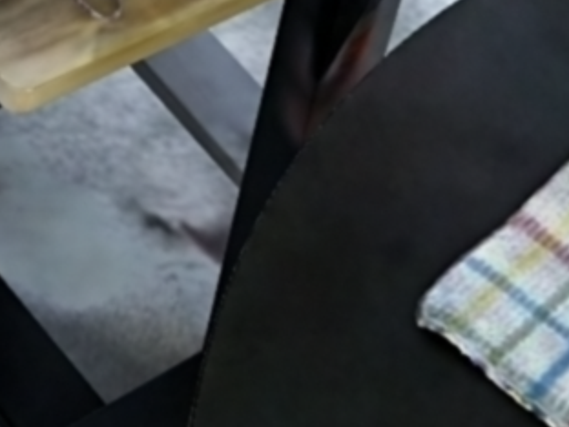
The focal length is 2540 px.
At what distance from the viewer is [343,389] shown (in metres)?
1.370

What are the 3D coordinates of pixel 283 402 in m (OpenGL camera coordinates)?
(0.000, -0.101, -1.359)

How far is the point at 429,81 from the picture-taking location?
59.49 inches

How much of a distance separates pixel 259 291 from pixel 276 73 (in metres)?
0.484

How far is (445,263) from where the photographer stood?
143.1 cm

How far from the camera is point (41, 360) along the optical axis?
2145 millimetres

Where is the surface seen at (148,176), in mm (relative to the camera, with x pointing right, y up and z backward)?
(-128, 35, -2399)

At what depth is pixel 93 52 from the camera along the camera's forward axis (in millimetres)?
1515

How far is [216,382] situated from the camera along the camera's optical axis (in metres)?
1.360

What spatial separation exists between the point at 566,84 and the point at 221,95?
0.855 metres

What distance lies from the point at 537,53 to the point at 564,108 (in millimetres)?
44

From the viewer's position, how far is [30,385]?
2.128 meters

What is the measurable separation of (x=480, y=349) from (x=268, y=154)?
0.558 meters

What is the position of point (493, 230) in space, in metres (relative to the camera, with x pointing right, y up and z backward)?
(0.119, -0.010, -1.450)

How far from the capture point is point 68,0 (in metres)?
1.536

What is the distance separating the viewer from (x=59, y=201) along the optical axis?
2365 millimetres

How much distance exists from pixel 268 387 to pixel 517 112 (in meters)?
0.256
